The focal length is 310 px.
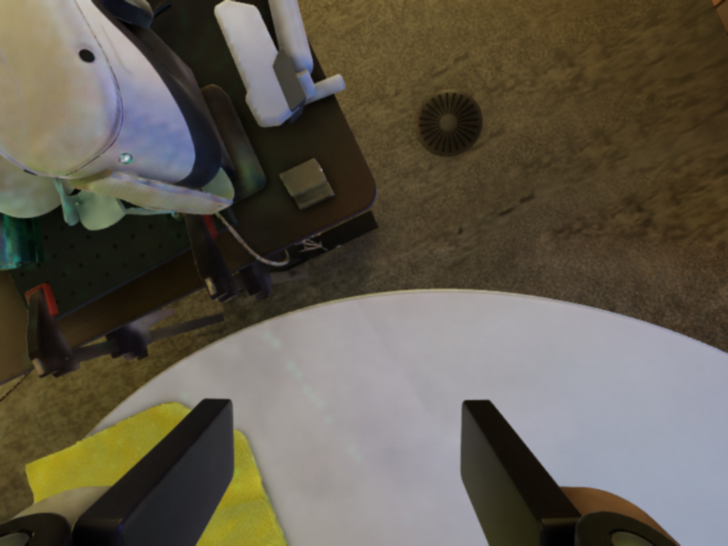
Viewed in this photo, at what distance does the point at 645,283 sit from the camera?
101.7 centimetres

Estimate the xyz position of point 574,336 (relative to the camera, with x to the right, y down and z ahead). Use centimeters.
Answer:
(24.0, 7.2, 35.7)

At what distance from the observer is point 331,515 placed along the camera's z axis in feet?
1.285

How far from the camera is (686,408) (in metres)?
0.348

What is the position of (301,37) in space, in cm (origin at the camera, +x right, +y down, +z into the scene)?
(-6.5, -24.7, 32.8)

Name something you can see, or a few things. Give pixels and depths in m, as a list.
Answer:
- white grey assembly (287, 85): 0.314 m

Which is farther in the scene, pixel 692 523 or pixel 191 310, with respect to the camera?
pixel 191 310

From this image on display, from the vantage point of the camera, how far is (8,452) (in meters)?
1.265

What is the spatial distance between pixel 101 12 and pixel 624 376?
54.2 centimetres

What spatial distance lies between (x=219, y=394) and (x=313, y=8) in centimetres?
128.1

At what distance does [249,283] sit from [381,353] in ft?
0.628

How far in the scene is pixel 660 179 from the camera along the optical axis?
100.3cm

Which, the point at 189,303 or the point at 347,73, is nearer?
the point at 347,73

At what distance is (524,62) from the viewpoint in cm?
103.1

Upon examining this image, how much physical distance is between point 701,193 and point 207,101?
1.404 m

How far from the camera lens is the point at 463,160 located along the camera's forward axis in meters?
1.060

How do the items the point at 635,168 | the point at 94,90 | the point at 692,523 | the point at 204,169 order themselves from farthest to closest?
1. the point at 635,168
2. the point at 692,523
3. the point at 204,169
4. the point at 94,90

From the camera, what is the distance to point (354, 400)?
0.384m
